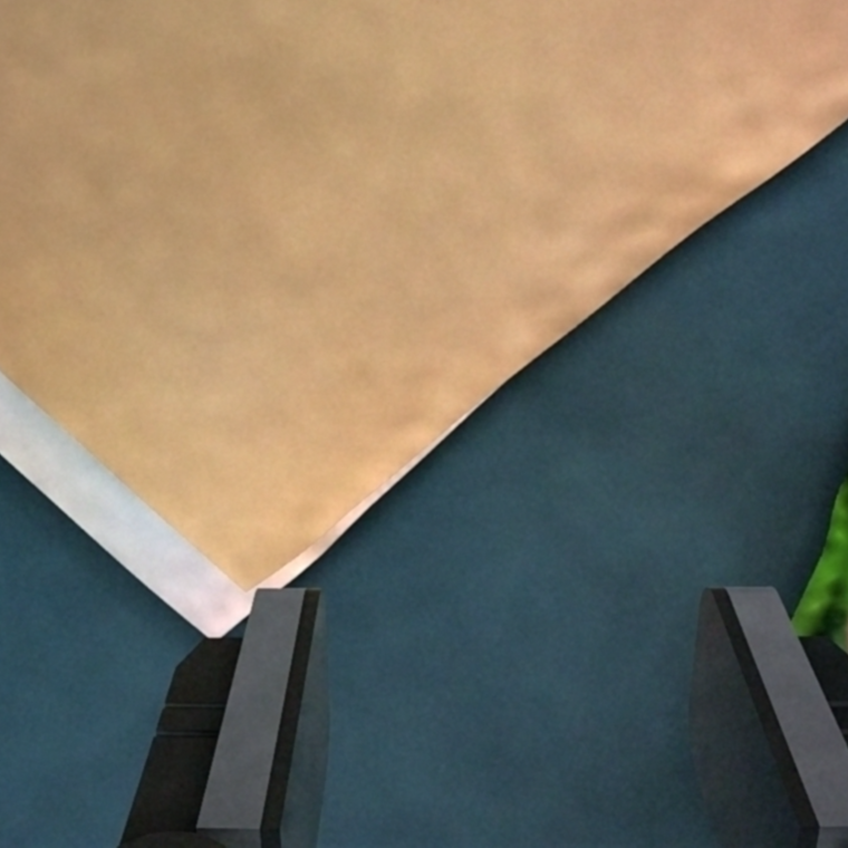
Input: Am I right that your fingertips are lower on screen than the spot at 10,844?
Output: No.
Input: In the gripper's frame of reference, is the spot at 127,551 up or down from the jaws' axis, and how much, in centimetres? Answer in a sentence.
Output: The up/down offset of the spot at 127,551 from the tool axis, in gripper coordinates, is 3.4cm down.
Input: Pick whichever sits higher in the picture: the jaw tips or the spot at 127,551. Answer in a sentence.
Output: In the picture, the spot at 127,551 appears higher than the jaw tips.
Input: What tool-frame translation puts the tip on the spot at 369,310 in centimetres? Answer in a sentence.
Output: 1.8cm left, 1.0cm up and 8.1cm forward to get there.
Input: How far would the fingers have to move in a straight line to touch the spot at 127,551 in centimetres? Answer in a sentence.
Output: I'd put it at 10.7cm.
